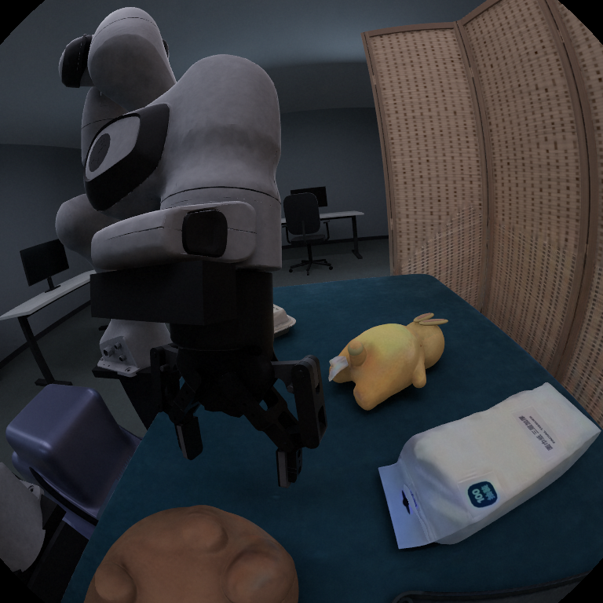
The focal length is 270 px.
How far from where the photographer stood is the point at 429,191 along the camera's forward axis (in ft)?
2.918

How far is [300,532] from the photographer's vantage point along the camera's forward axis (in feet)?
0.685

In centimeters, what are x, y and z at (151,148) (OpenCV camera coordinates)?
(-9.9, -10.1, 14.2)

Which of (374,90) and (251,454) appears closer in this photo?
(251,454)

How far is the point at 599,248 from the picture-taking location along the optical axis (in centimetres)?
37.7

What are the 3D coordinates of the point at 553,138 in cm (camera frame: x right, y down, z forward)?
(69.5, -45.0, 42.3)

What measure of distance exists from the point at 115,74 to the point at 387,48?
3.421ft

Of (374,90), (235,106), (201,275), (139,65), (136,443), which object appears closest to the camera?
(201,275)

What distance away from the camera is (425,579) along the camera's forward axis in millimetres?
135

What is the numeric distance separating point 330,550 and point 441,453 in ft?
0.475

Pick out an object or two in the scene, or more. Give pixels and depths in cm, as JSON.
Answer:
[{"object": "yellow plush toy", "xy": [403, 363], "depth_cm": 35.0}, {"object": "white soft pack", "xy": [491, 454], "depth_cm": 18.7}]

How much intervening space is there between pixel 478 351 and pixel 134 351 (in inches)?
27.45

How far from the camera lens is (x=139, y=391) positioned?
53.3 cm

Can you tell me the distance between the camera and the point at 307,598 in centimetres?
13.7

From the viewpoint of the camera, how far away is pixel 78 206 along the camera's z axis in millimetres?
353

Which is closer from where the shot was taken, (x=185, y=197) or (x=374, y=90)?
(x=185, y=197)

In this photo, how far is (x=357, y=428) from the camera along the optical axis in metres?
0.342

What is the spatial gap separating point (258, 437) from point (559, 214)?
35.67 inches
